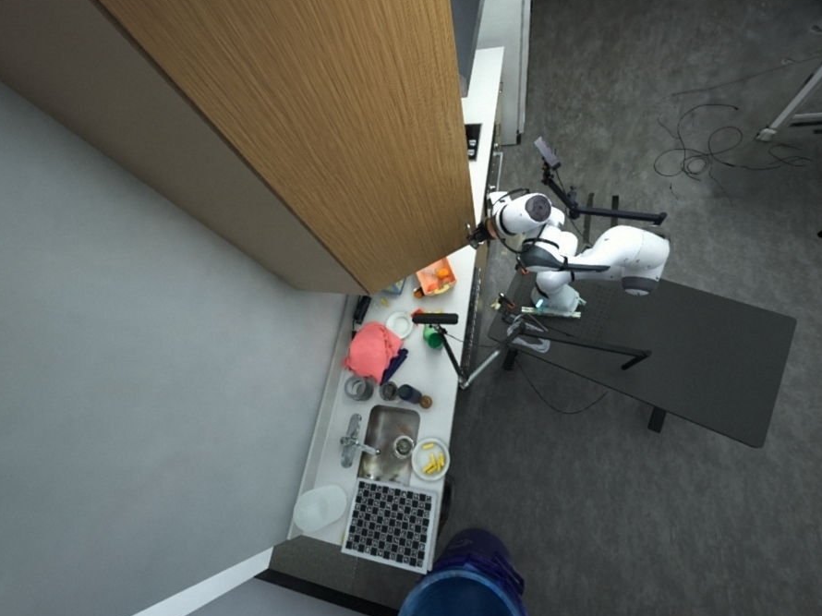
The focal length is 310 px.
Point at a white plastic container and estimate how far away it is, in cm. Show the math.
Location: (308, 509)
Edge pixels: (293, 519), (345, 494)
Apparent size = √((345 − 293)² + (519 − 494)²) = 58 px
Real size ≈ 24.1 cm
Depth = focal length × real size ÷ apparent size = 310 × 24.1 ÷ 58 = 128.8 cm
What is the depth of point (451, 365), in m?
1.582
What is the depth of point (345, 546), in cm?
140.4
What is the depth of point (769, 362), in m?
1.345
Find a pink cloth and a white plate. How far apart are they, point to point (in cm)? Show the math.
Pink cloth: at (366, 348), depth ≈ 163.3 cm
White plate: at (420, 457), depth ≈ 147.4 cm
Gap in the image plane ≈ 58.0 cm
Depth gap = 163.3 − 147.4 = 15.9 cm
Straight-line distance = √(gap in the image plane² + depth gap²) = √(58.0² + 15.9²) = 60.1 cm
